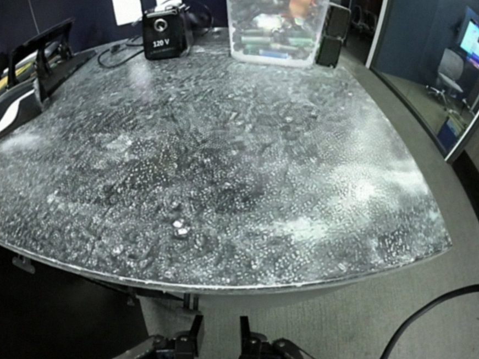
The distance from the camera to the black electric pencil sharpener at x=159, y=22 is 11 inches.
The distance from the camera to the point at x=329, y=85 is 11 inches.
The distance from the camera to the point at x=22, y=275 is 9 inches.
